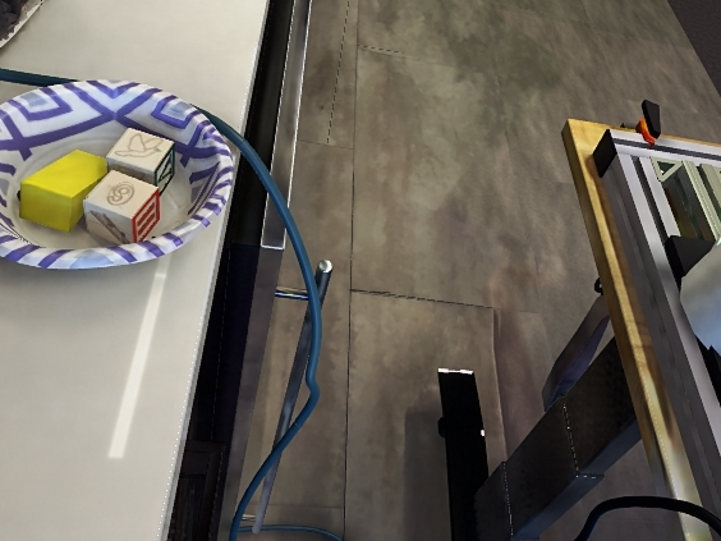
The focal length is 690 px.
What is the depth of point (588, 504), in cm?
131.3
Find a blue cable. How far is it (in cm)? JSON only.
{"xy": [242, 146], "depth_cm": 48.4}
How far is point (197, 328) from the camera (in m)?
0.388
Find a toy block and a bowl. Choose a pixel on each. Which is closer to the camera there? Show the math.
Toy block: at (129, 206), depth: about 39.3 cm
Bowl: at (203, 166), depth: about 44.1 cm
Depths: 39.3 < 44.1
Closer to the camera: toy block
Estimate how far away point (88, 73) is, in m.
0.503
